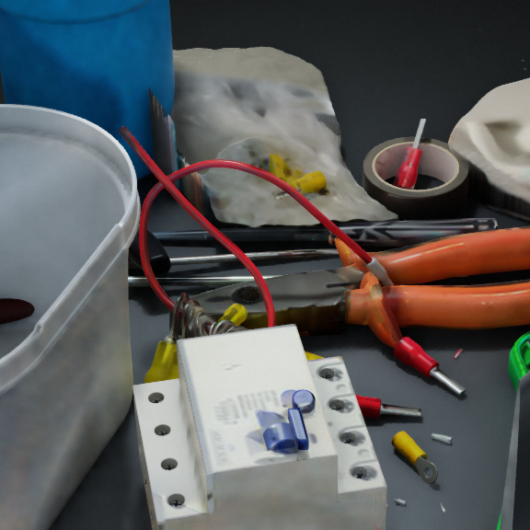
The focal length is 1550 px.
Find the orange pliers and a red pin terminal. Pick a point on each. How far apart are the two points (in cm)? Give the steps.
Orange pliers: pixel (362, 305), depth: about 69.6 cm
Red pin terminal: pixel (410, 354), depth: about 68.4 cm
Gap in the image plane: about 3.0 cm
Depth gap = 69.6 - 68.4 = 1.2 cm
Total distance = sqrt(gap in the image plane^2 + depth gap^2) = sqrt(3.0^2 + 1.2^2) = 3.2 cm
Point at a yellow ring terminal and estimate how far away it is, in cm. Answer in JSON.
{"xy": [409, 453], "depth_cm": 64.1}
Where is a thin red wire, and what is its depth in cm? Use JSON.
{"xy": [236, 315], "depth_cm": 67.7}
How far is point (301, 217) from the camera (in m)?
0.75
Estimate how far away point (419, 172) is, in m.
0.81
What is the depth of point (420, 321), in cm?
69.7
